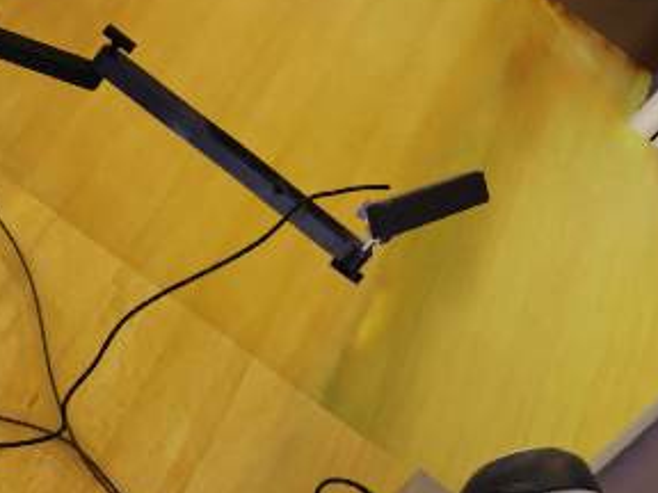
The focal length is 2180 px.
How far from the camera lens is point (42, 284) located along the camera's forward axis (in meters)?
3.592

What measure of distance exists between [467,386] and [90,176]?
815 mm

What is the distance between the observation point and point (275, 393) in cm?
374.9

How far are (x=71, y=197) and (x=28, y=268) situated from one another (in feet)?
0.741

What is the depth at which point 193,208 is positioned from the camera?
3.952 metres

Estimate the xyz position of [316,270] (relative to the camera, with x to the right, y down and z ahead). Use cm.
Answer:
(-2.3, 4.5, 404.1)

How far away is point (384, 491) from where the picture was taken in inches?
147.49

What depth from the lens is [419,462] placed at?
151.72 inches

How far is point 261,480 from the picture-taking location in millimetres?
3586

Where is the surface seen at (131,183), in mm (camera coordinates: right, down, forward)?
(-354, -113, 3898)

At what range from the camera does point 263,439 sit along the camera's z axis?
11.994ft

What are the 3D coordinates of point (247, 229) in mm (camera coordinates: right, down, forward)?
(-149, -32, 4004)

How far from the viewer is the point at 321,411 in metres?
3.787

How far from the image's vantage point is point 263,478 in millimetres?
3593
